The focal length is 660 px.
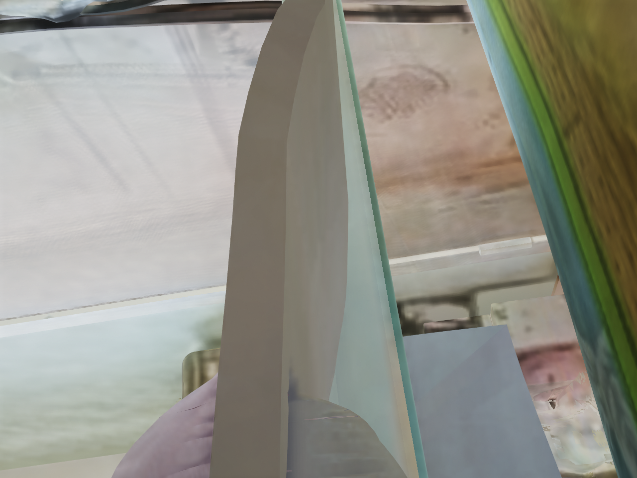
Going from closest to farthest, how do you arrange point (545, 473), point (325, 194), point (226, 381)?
point (226, 381) < point (325, 194) < point (545, 473)

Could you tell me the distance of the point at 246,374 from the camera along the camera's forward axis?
64mm

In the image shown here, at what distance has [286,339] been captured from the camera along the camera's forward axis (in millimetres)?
70

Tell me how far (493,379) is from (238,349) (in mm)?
211

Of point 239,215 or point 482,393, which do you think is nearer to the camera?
point 239,215

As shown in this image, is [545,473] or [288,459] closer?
[288,459]

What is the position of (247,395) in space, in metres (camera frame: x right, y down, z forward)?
(-0.007, 0.015, 0.062)

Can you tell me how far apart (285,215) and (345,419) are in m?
0.024

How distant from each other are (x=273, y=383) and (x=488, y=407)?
20.6 cm

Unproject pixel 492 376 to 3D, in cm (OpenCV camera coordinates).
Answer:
(6.8, 5.3, 25.8)

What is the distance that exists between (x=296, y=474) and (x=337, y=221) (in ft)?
0.217

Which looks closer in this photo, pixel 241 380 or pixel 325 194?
pixel 241 380

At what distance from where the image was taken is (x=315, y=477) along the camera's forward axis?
0.069 metres

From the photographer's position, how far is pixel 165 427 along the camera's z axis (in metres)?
0.069

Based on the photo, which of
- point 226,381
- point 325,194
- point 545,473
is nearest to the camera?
point 226,381

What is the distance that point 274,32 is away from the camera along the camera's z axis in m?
0.097

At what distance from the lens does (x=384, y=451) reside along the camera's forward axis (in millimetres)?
72

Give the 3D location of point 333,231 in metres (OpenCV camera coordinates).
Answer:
(0.003, -0.001, 0.127)

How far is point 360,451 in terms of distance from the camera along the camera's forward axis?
0.234 feet

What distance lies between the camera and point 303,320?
88 millimetres

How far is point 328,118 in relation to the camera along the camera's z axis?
0.114 metres

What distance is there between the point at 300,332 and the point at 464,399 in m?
0.185
